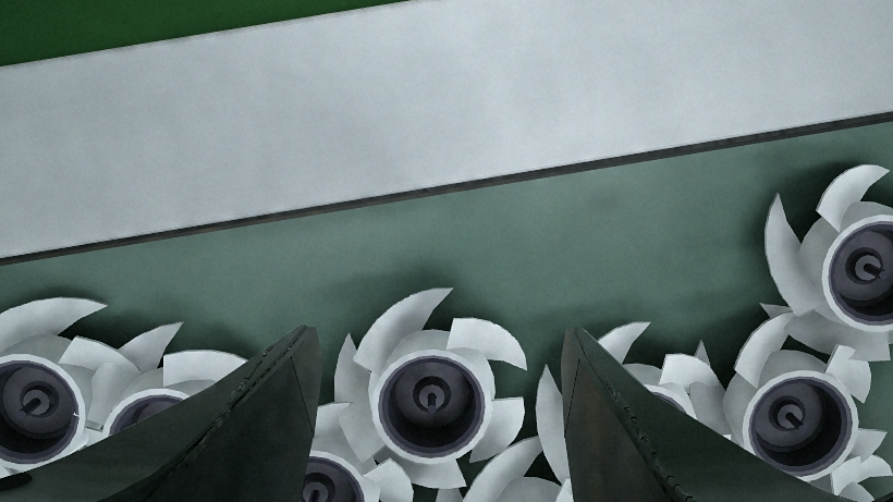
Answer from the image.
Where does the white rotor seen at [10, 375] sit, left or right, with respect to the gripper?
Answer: left
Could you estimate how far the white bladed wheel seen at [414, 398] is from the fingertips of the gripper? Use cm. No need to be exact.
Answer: 5
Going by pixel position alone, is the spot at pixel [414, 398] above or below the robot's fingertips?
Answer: below
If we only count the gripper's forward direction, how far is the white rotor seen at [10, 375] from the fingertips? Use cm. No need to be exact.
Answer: 1
